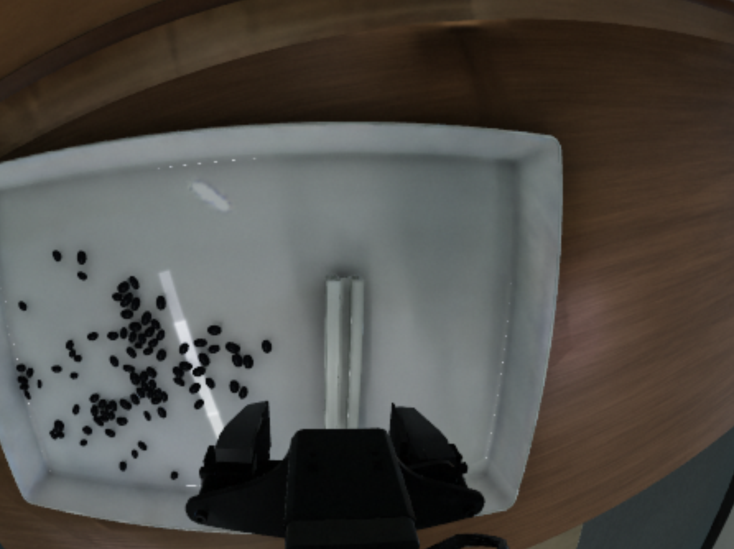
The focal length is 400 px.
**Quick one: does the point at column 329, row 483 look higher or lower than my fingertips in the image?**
lower

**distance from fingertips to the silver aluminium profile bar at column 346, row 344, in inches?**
2.3

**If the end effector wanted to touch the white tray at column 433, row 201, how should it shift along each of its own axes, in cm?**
right 6.3, up 10.1 and forward 7.4

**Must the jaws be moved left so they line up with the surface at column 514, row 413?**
no

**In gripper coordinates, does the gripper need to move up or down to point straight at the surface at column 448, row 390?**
down

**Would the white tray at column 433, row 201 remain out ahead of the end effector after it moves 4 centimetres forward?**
yes

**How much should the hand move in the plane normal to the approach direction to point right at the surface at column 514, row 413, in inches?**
right 5.1 and down 1.4

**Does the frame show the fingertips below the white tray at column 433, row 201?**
yes

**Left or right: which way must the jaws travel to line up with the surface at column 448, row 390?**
right

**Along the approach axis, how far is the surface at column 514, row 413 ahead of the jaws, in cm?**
5.8

